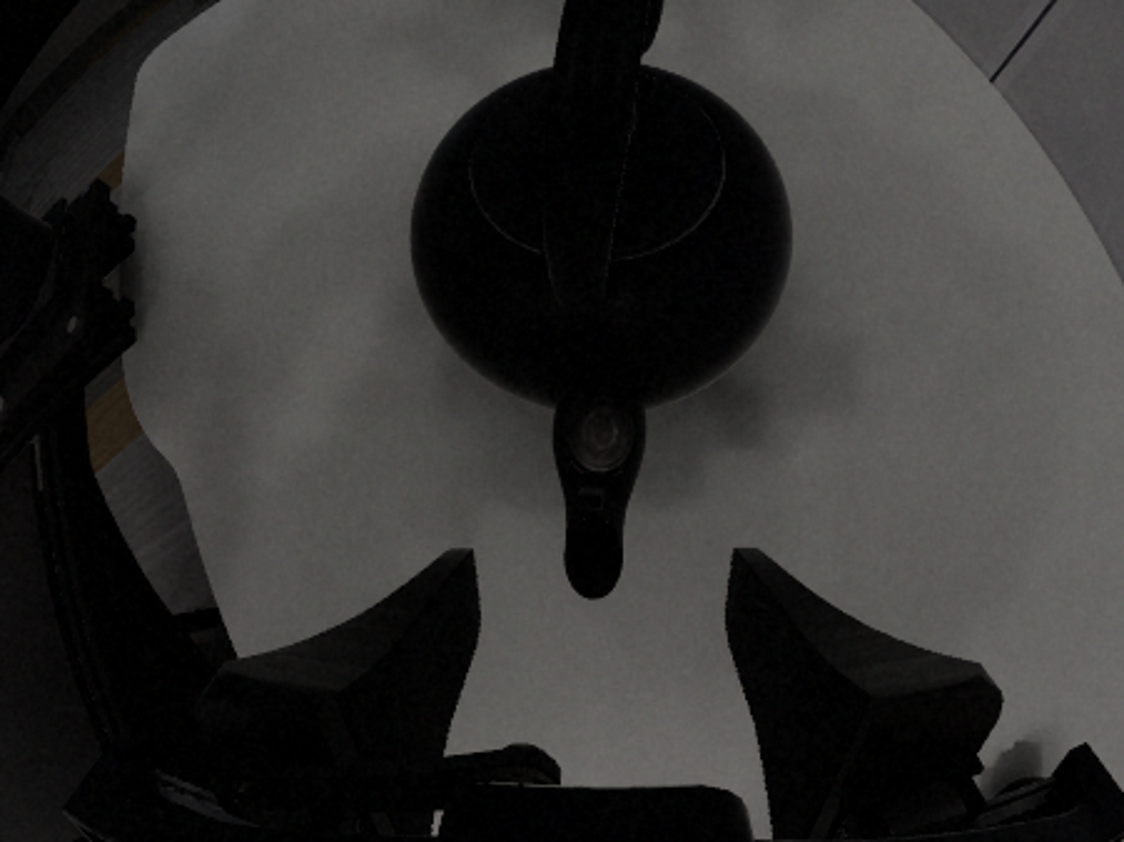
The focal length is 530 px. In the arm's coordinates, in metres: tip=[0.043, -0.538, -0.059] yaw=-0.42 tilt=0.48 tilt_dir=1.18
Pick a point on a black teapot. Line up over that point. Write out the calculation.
Black teapot: at (469, 277)
Spot straight below the gripper: (603, 578)
Error right in the image ≈ -0.038 m
Error up in the image ≈ 0.080 m
Image right, in the arm's axes = (cos(yaw), sin(yaw)) = (cos(-0.42), sin(-0.42)) = (0.913, -0.408)
Image up, in the arm's axes = (-sin(yaw), cos(yaw)) = (0.408, 0.913)
Move = error right × image right + error up × image up = -0.038 × (0.913, -0.408) + 0.080 × (0.408, 0.913) = (-0.002, 0.089) m
New position = tip + move = (0.043, -0.538) + (-0.002, 0.089) = (0.041, -0.449) m
Length of the move = √((-0.002)² + 0.089²) = 0.089 m
Lined up before moving (within 0.02 m)? 0.089 ≥ 0.02, so no
